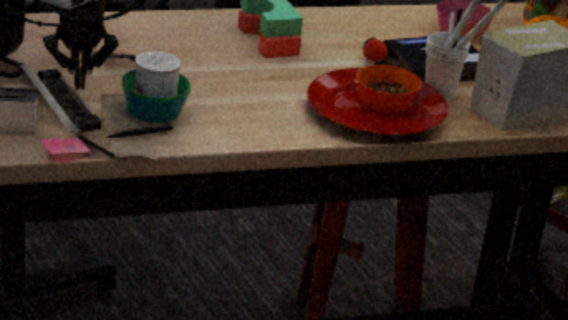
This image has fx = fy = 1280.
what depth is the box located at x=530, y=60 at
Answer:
2.26 meters
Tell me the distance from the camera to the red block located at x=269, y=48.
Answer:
2.49 meters
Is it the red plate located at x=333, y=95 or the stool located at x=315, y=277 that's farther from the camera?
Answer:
the stool
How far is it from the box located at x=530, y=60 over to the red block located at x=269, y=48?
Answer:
0.52 meters
